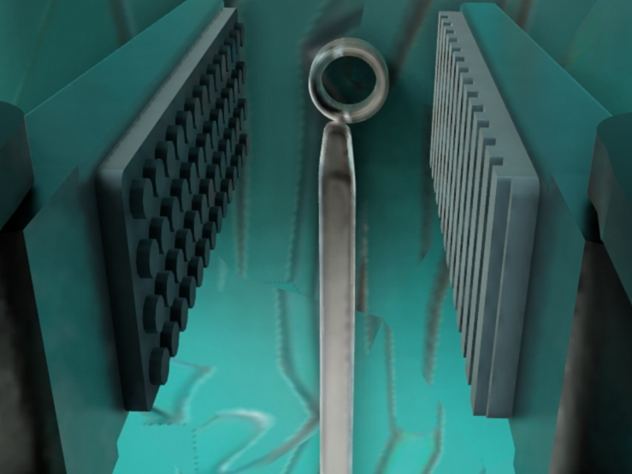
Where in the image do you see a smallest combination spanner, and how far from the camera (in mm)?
[339, 260], 139 mm

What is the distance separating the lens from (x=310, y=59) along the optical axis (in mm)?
129

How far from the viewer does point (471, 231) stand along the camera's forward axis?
7.4 centimetres

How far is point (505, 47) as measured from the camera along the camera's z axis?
0.091m

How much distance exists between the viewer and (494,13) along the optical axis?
107mm

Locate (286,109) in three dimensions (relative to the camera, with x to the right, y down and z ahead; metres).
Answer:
(-0.005, -0.020, 0.132)

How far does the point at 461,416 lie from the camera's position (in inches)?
6.20

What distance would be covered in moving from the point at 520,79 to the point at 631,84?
0.187 feet

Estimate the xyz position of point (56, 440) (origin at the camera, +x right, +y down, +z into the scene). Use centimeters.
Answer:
(-1.7, 1.3, 5.6)

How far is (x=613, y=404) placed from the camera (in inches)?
2.02

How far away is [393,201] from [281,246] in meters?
0.021

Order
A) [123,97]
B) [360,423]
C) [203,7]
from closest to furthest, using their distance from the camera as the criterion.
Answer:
[123,97] → [203,7] → [360,423]

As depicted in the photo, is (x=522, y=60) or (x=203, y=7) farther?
(x=203, y=7)

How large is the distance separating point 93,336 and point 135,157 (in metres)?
0.014

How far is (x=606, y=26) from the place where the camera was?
124 millimetres

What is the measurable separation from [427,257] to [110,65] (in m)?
0.074

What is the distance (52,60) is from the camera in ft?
0.429
